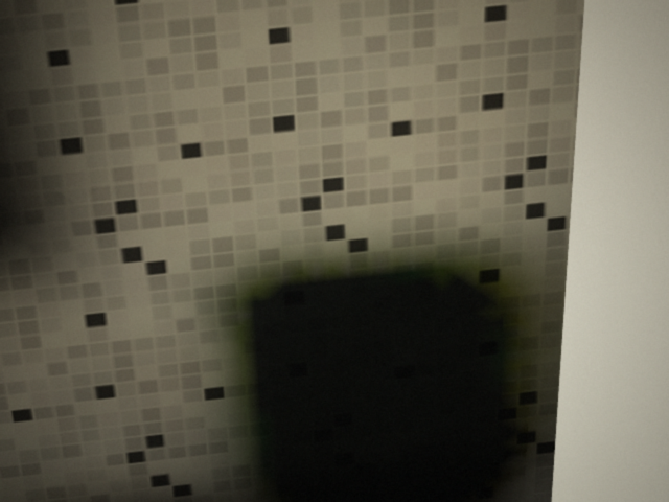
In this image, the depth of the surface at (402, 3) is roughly 11.5 feet.
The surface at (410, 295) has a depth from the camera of 12.8 feet.
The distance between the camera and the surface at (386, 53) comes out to 11.7 feet.
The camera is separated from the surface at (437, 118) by 12.0 feet.
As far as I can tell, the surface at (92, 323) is 12.7 feet from the camera.
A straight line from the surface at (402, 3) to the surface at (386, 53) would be 0.3 feet long.
